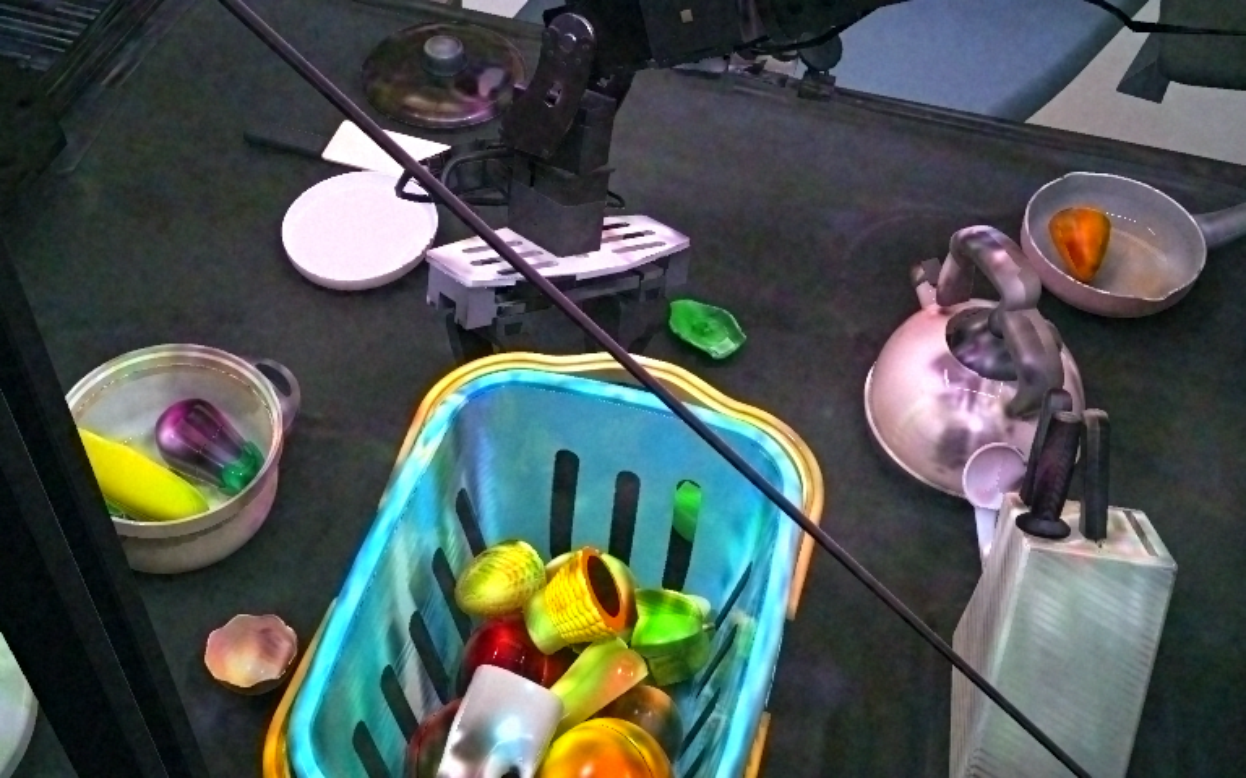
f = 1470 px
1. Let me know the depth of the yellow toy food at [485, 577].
~70.5 centimeters
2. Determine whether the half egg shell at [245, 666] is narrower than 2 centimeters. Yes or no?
No
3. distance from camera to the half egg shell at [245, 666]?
~73.6 centimeters
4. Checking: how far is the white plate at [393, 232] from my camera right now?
~94.6 centimeters
